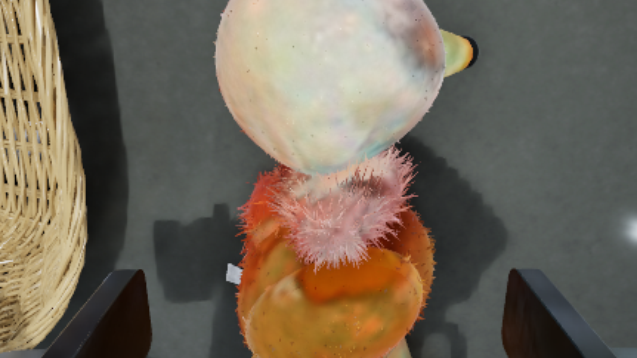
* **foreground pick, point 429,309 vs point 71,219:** point 71,219
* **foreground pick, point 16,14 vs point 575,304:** point 16,14
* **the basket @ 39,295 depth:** 9.0 inches
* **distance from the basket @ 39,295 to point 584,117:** 10.6 inches
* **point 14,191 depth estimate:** 9.6 inches
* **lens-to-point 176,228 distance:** 10.1 inches
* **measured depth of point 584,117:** 9.4 inches
